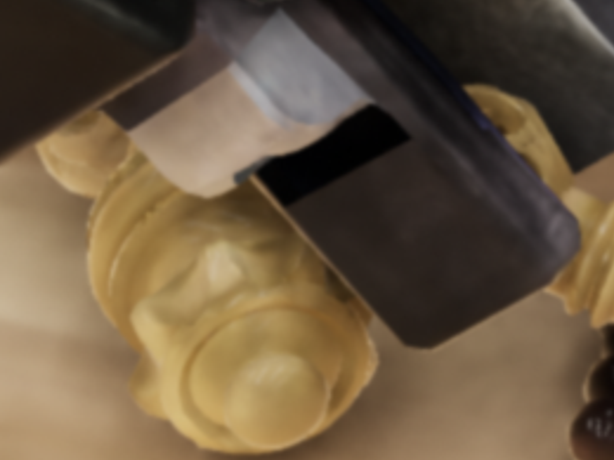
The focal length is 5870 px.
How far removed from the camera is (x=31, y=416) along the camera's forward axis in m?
0.59

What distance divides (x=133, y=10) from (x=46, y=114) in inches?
0.59

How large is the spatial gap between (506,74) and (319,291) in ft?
0.09

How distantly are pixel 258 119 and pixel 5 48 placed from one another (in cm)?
2.8

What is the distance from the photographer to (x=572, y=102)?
1.867 feet

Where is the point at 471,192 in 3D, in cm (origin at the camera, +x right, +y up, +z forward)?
(1.5, 0.3, 54.4)

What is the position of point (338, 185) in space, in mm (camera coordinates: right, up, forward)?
(3, 4, 549)

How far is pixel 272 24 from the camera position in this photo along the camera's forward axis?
537mm

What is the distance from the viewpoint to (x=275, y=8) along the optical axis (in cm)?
53.8

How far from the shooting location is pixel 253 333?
0.57 metres

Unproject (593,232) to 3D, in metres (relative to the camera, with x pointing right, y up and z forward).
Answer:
(0.027, 0.000, 0.560)

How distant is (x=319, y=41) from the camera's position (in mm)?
540

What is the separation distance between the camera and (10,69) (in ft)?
1.70

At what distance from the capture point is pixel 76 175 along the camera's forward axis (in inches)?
23.93

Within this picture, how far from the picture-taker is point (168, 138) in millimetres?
539
